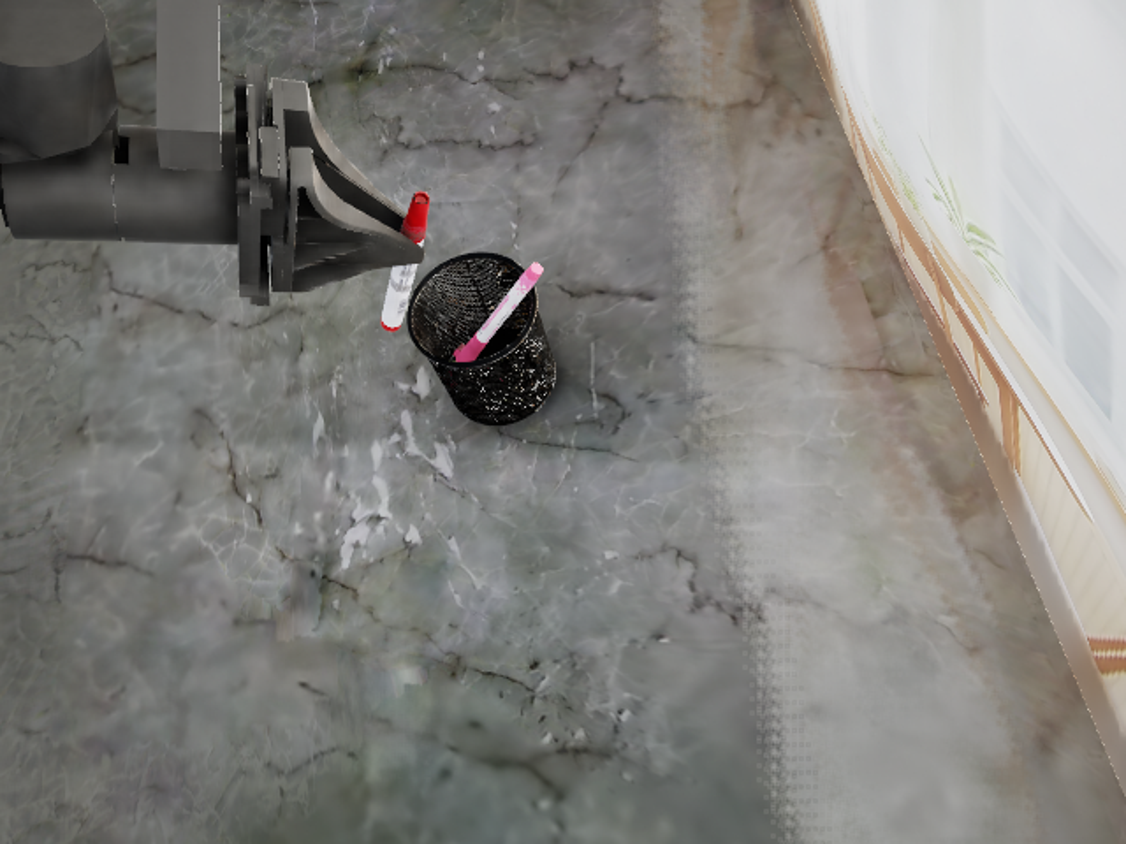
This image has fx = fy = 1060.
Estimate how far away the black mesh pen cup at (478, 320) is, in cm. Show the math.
Actual size ≈ 12.8 cm
Edge pixels: (441, 263), (537, 409)
Apparent size = √((537 - 441)² + (409 - 263)²) = 175 px
Depth = focal length × actual size / apparent size = 1060 × 12.8 / 175 = 77.5 cm
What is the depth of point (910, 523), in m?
0.700
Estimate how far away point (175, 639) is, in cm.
74.9
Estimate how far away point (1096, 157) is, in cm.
29.9
